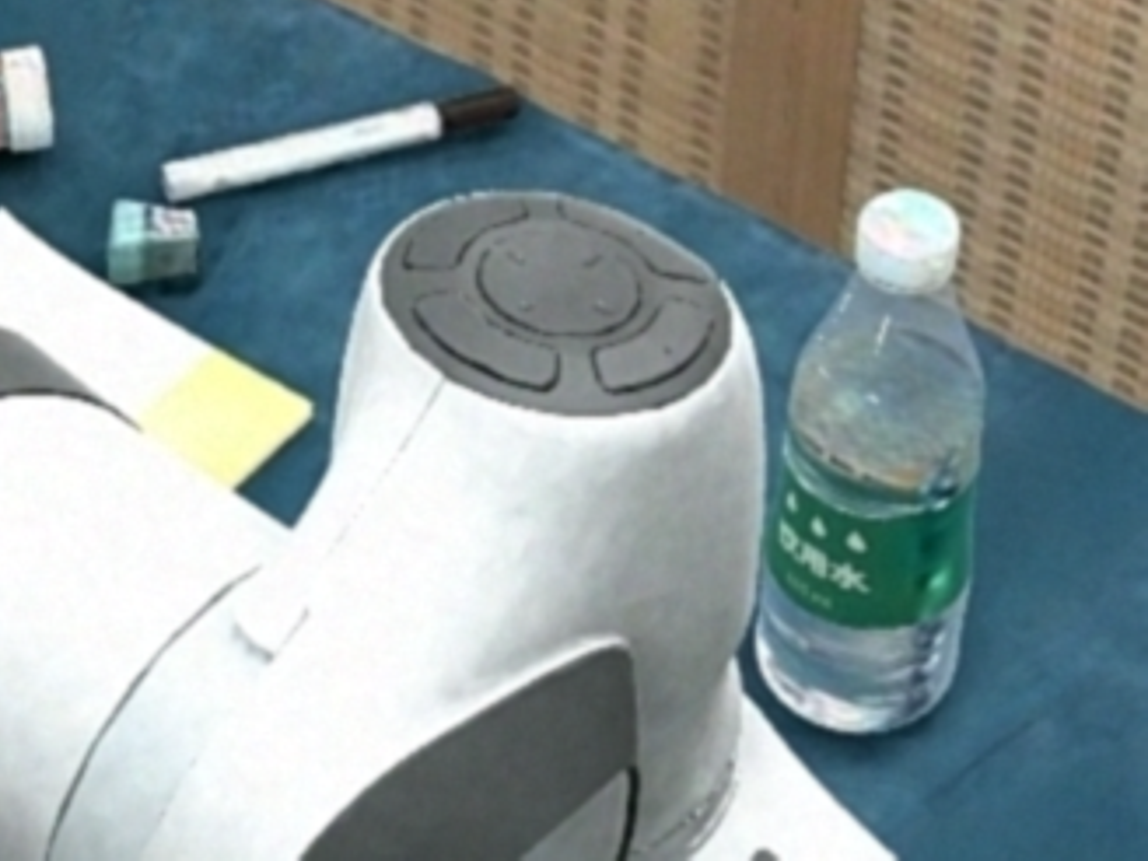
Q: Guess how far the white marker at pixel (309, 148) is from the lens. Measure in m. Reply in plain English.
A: Looking through the camera, the white marker at pixel (309, 148) is about 1.8 meters away.
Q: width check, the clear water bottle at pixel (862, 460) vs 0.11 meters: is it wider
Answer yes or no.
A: no
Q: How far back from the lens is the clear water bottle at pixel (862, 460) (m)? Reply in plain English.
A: The camera is separated from the clear water bottle at pixel (862, 460) by 1.5 meters.
